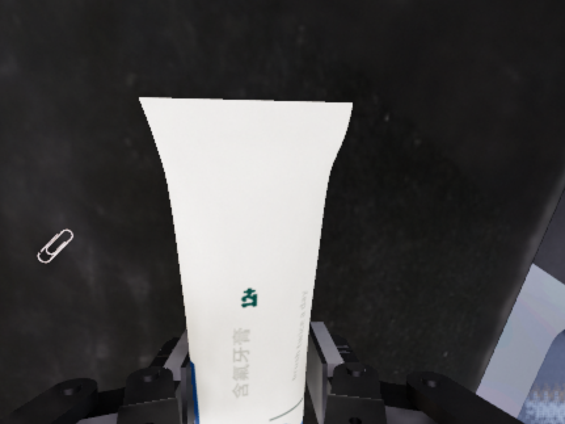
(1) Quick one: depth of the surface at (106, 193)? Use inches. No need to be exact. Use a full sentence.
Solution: The camera sees the surface at (106, 193) at a depth of 8 inches.
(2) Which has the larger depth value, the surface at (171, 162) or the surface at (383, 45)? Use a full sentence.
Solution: Of the surface at (171, 162) and the surface at (383, 45), the one with the larger depth is the surface at (383, 45).
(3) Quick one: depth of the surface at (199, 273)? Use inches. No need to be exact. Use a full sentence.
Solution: In this image, the depth of the surface at (199, 273) is roughly 4 inches.
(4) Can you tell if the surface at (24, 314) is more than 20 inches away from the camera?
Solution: No
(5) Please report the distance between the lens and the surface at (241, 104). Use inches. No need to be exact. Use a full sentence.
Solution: Measured from the camera, the surface at (241, 104) is 4 inches away.
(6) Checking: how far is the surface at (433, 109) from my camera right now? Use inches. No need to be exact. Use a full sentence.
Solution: The depth of the surface at (433, 109) is 8 inches.
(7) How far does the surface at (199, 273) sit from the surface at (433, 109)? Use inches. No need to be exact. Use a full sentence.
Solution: The actual distance between the surface at (433, 109) and the surface at (199, 273) is close to 6 inches.
